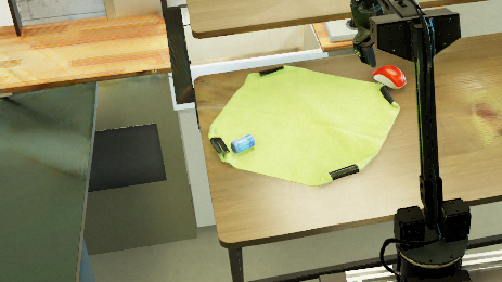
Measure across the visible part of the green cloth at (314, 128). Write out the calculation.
Actual size ≈ 29.3 cm
Edge pixels: (221, 110), (383, 142)
Apparent size = √((383 − 221)² + (142 − 110)²) = 165 px
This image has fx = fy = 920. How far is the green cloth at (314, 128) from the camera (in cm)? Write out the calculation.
Distance = focal length × actual size / apparent size = 920 × 29.3 / 165 = 163.4 cm
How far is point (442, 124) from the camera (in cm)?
157.3
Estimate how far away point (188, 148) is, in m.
2.150
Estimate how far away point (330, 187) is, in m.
1.449
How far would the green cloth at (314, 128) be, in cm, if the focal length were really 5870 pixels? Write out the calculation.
Distance = focal length × actual size / apparent size = 5870 × 29.3 / 165 = 1042.4 cm
